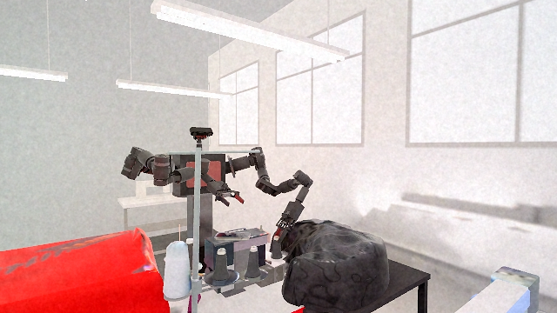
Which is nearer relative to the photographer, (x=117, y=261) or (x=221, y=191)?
(x=117, y=261)

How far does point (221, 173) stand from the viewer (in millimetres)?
1934

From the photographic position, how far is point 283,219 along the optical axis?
4.942ft

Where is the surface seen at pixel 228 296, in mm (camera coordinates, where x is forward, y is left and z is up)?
(1282, 229, -640)

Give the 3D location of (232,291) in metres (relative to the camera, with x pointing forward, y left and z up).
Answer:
(1.320, 0.215, -0.638)

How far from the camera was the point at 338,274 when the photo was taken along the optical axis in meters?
1.19

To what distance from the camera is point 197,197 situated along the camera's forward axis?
1.01 meters

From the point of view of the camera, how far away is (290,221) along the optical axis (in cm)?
146.5

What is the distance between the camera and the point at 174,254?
0.91 m

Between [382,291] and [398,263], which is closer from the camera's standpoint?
[382,291]

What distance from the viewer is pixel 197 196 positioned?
1011 mm

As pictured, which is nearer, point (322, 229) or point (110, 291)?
point (110, 291)

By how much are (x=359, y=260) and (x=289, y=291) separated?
33.9 centimetres

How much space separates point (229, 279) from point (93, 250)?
0.49 metres

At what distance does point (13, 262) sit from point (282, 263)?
1037 mm

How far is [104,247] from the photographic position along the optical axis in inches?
40.19

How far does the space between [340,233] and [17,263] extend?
138.0cm
